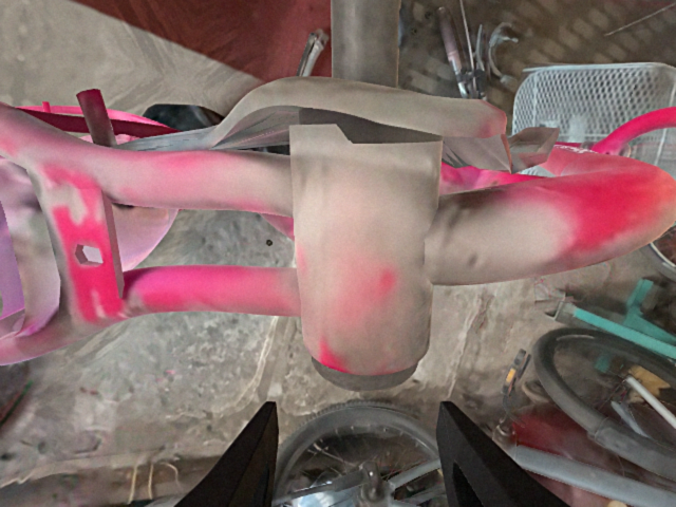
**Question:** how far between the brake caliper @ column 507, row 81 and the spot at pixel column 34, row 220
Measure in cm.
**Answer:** 92.7 cm

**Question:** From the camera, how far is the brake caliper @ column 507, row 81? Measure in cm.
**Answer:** 80.2 cm

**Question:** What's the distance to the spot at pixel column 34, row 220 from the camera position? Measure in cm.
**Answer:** 10.0 cm

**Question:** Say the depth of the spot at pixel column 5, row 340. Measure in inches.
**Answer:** 4.4 in

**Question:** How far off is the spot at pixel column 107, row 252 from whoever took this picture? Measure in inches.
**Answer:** 3.8 in

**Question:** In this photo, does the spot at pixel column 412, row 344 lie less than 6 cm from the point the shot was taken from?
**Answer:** No

